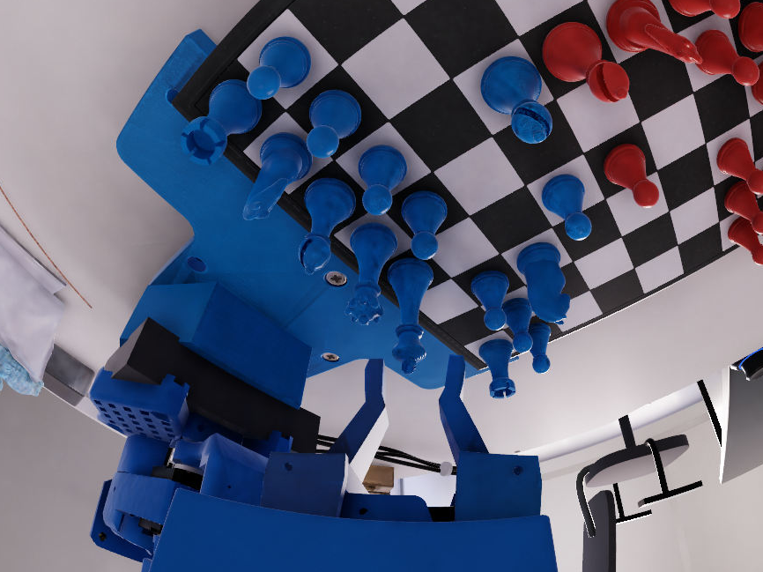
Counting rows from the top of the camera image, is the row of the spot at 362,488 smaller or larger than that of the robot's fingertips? larger
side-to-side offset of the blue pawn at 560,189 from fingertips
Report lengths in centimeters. right 3.9 centimeters
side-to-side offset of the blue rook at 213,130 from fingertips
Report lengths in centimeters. left 5.4 centimeters
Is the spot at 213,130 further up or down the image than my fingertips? up
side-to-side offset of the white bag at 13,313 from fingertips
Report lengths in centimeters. left 28.2 centimeters
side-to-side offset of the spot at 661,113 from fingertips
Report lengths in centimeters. right 7.2 centimeters
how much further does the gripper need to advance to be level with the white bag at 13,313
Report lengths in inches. 0.9 inches
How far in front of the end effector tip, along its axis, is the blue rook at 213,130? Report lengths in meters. 0.016 meters
